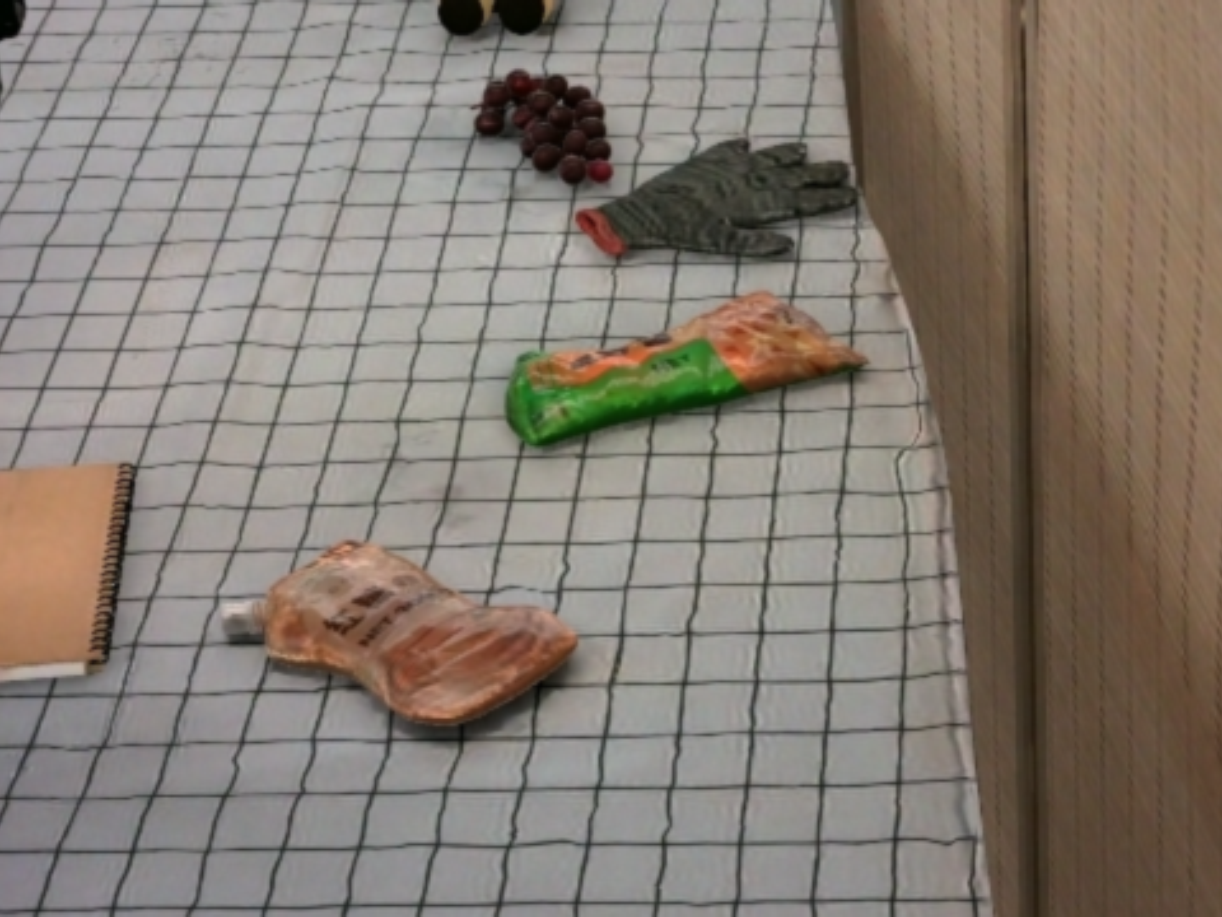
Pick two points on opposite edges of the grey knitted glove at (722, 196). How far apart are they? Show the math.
Actual span ≈ 14.8 cm
Edge pixels: (626, 195), (857, 199)
Apparent span = sqrt((857 - 626)^2 + (199 - 195)^2) = 231 px
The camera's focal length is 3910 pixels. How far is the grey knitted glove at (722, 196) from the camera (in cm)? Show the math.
Distance = focal length * actual span / apparent span = 3910 * 14.8 / 231 = 250.5 cm
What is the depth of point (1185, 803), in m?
2.329
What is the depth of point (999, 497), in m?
2.720
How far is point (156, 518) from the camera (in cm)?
220.3
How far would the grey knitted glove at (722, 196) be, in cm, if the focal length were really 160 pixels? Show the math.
Distance = focal length * actual span / apparent span = 160 * 14.8 / 231 = 10.3 cm
